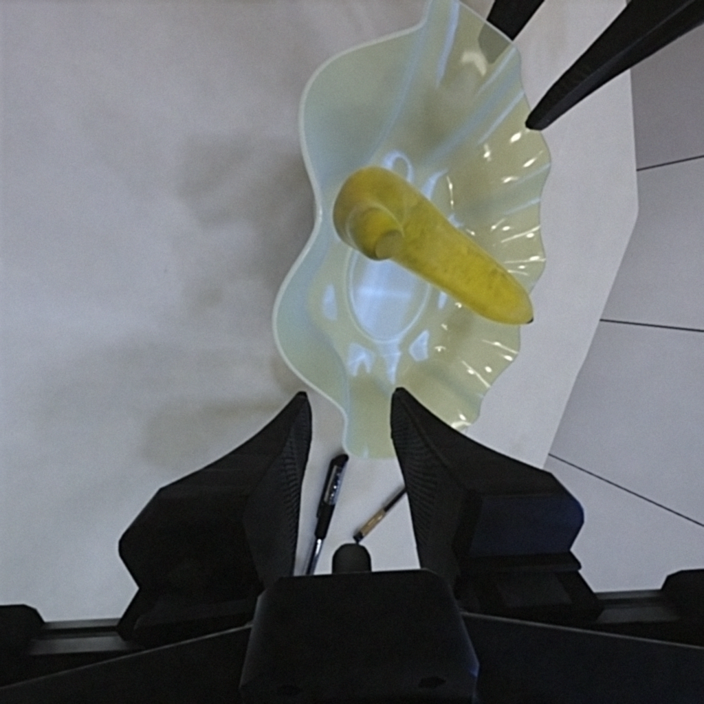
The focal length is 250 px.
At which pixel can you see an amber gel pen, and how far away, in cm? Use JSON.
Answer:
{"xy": [367, 528], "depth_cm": 23.4}

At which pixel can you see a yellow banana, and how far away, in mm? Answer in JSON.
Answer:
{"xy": [361, 214], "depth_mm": 78}

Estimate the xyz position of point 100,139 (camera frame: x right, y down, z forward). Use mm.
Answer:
(-86, -72, 86)

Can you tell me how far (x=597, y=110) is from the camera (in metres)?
0.34

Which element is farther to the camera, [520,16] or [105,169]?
[520,16]

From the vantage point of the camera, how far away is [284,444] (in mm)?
73

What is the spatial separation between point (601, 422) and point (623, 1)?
30.60 inches

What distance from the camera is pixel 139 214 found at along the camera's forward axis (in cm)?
9.6

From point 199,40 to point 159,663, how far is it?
17.0cm

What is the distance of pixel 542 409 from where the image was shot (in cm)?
55.5

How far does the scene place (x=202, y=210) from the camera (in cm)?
10.7

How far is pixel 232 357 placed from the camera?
130 mm

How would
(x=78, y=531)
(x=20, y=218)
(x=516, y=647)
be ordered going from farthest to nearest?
(x=78, y=531) > (x=20, y=218) > (x=516, y=647)

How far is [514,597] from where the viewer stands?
4.7 cm

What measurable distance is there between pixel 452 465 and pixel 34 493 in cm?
15.3

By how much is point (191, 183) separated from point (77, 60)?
0.04m

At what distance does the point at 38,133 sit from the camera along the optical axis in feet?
0.26

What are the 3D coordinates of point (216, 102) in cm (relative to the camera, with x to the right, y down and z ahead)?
(-5.5, -10.0, 10.1)

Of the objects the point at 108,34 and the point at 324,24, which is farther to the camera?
the point at 324,24
